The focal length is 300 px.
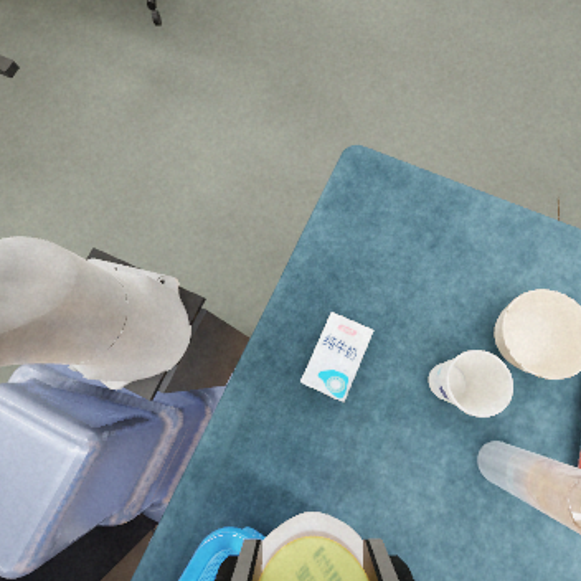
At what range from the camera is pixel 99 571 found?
1.674ft

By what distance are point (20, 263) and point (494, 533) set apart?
1.991 ft

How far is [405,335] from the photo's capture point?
0.446 m

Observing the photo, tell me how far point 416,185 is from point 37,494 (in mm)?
713

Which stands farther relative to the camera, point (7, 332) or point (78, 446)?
point (78, 446)

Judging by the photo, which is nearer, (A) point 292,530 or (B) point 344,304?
(A) point 292,530

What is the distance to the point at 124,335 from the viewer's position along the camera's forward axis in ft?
1.101

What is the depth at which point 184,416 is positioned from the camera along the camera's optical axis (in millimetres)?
636

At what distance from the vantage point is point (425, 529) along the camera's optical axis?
1.212ft

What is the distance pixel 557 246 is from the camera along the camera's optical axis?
472mm

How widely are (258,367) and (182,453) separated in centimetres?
43.9

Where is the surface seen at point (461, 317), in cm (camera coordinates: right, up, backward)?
(26.3, -4.8, -44.9)

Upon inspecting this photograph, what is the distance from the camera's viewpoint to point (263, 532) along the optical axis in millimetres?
381

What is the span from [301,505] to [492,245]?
19.21 inches

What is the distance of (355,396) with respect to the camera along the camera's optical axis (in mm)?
425

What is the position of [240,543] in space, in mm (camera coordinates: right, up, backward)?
(-51, -266, -289)

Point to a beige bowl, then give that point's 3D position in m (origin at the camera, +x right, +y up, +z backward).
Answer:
(547,349), at (0.375, -0.091, -0.417)

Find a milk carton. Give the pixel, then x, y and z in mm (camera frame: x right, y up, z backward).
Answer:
(344,334), at (76, -67, -411)

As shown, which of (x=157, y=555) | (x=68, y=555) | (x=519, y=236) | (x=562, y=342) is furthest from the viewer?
(x=68, y=555)

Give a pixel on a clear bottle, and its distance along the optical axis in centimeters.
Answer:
(510,467), 32.3 centimeters
